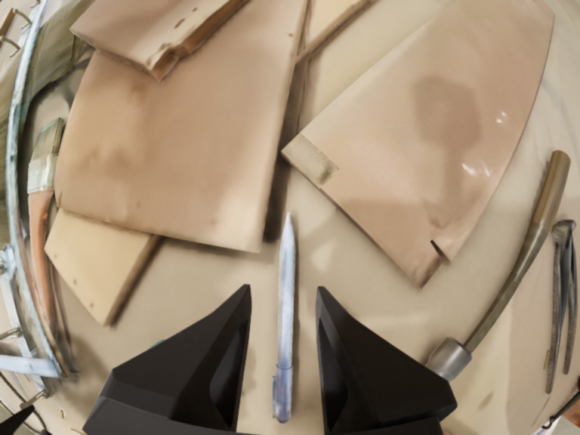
**You're trying to reach the brown board at (x=223, y=143). Move left or right?**
left

**Range to the brown board at (x=223, y=143)?**
~13.1 cm

**How much farther forward along the tool axis is the surface at (x=420, y=196) than the fingertips?**
~4.1 cm

**Determine the lateral and vertical displacement of the end effector required to align it with the surface at (x=420, y=196) in the gripper's own frame.**
right 8.0 cm, then up 3.5 cm

**how much to nudge the hand left or right for the surface at (x=442, y=117)**
right 10.4 cm

**Say the move that gets the fingers lined up with the surface at (x=390, y=128).**
right 6.3 cm, then up 7.2 cm

